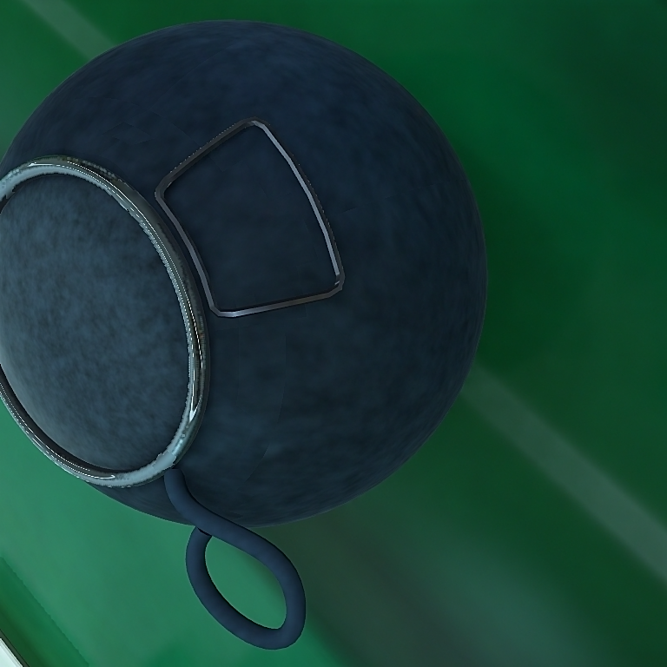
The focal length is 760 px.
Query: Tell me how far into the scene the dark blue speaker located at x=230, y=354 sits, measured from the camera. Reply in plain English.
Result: Relative to the camera, the dark blue speaker located at x=230, y=354 sits at a depth of 144 millimeters.
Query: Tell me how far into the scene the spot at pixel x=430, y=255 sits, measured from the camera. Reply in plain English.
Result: Relative to the camera, the spot at pixel x=430, y=255 sits at a depth of 160 millimeters.
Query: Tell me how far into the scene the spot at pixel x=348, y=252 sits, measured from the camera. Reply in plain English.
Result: Relative to the camera, the spot at pixel x=348, y=252 sits at a depth of 148 millimeters.
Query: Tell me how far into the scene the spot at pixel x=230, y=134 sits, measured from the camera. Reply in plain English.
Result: Relative to the camera, the spot at pixel x=230, y=134 sits at a depth of 145 millimeters.
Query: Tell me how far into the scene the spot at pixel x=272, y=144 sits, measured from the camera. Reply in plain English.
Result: Relative to the camera, the spot at pixel x=272, y=144 sits at a depth of 147 millimeters.
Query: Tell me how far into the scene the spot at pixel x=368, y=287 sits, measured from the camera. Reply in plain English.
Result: Relative to the camera, the spot at pixel x=368, y=287 sits at a depth of 150 millimeters.
